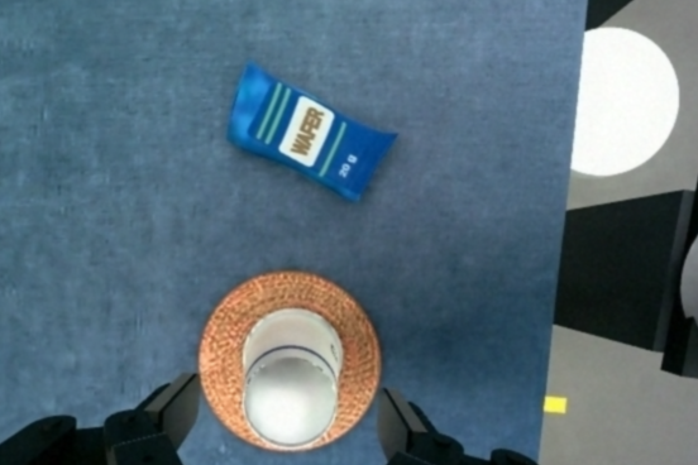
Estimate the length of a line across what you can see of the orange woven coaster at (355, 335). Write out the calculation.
True span ≈ 15.6 cm
Opposite edges: (225, 297), (353, 425)
Span in the image = √((353 - 225)² + (425 - 297)²) = 181 px
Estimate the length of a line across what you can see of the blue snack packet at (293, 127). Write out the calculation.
True span ≈ 12.2 cm
Opposite edges: (234, 98), (375, 168)
Span in the image = √((375 - 234)² + (168 - 98)²) = 157 px
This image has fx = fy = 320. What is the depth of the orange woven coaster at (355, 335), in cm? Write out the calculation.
Distance = focal length · true span / span in the image = 320 · 15.6 / 181 = 27.6 cm
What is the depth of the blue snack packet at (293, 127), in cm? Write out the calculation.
Distance = focal length · true span / span in the image = 320 · 12.2 / 157 = 24.9 cm
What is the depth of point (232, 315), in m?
0.275
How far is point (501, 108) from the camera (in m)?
0.269
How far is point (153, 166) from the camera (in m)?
0.275
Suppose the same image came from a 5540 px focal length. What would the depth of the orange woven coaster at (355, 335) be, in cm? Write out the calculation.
Distance = focal length · true span / span in the image = 5540 · 15.6 / 181 = 477.5 cm
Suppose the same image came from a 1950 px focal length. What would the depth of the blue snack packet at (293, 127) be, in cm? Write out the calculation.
Distance = focal length · true span / span in the image = 1950 · 12.2 / 157 = 151.5 cm
